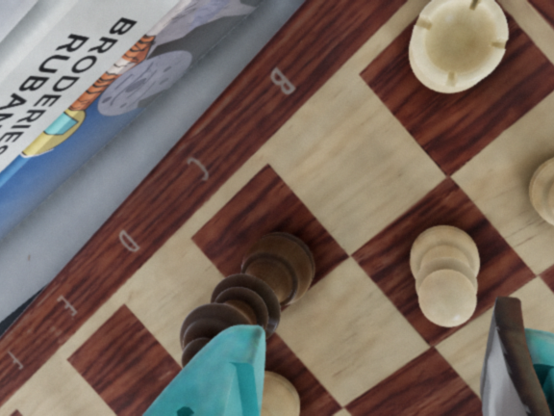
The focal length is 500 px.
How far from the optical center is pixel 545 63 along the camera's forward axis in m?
0.100

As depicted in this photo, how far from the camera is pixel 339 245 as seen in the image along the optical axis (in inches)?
4.85

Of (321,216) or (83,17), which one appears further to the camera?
(321,216)

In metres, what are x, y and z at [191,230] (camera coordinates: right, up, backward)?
(-0.023, -0.006, -0.134)

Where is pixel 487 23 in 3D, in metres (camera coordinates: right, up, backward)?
(0.031, 0.027, -0.072)

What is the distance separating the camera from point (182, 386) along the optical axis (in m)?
0.053

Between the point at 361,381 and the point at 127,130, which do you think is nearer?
the point at 361,381

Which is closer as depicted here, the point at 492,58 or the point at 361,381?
the point at 492,58

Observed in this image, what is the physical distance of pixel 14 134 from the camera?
123 mm

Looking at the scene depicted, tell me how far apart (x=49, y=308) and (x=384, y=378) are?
0.331 feet

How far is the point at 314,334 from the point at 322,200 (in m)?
0.036

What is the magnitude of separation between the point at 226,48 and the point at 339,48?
4.7 centimetres

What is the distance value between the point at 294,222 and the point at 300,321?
27 mm

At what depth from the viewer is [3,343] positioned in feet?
0.539

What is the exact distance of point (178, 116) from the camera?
15.6 centimetres

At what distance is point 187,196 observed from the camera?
0.132 m

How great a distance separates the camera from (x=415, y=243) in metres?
0.115
